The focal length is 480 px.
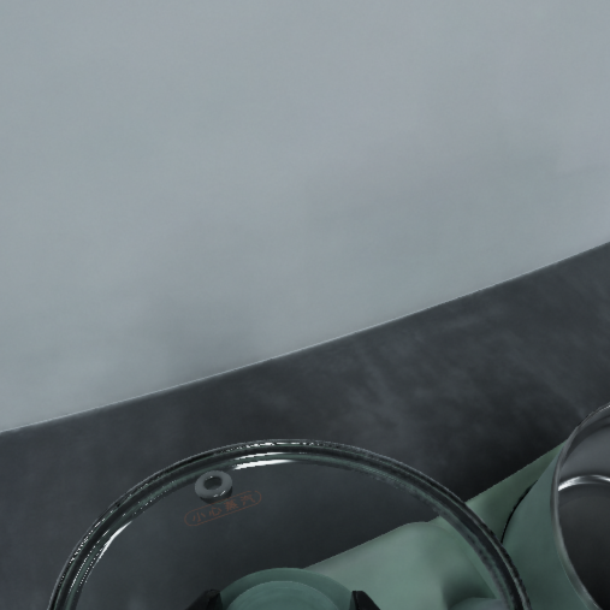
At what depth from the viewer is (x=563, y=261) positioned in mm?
576

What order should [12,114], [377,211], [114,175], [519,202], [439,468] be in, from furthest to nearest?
[519,202] → [377,211] → [439,468] → [114,175] → [12,114]

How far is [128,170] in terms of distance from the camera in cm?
29.3

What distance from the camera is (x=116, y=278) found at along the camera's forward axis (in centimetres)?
34.4

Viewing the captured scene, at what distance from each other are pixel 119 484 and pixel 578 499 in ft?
1.16

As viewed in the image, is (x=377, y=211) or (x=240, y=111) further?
(x=377, y=211)

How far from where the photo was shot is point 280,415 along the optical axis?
413mm

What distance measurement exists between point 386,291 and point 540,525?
30.0 cm

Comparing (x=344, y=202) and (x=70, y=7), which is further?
(x=344, y=202)

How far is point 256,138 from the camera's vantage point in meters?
0.32

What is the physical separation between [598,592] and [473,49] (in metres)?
0.41

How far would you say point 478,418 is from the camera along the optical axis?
40.7cm

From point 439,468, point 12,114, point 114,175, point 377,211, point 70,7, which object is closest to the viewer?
point 70,7

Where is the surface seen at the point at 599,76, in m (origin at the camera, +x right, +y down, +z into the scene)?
(0.318, -0.239, 0.402)

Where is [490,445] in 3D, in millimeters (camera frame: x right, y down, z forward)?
(161, 125, 385)

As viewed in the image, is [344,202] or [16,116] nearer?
[16,116]

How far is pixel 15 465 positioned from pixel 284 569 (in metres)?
0.35

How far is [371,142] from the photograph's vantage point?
0.35 meters

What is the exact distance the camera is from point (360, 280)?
1.487 feet

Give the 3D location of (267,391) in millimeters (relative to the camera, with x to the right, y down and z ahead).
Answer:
(-34, 79, 432)

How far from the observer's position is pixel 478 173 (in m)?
0.42

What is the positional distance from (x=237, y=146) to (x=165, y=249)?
9.5 cm

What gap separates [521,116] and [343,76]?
200mm
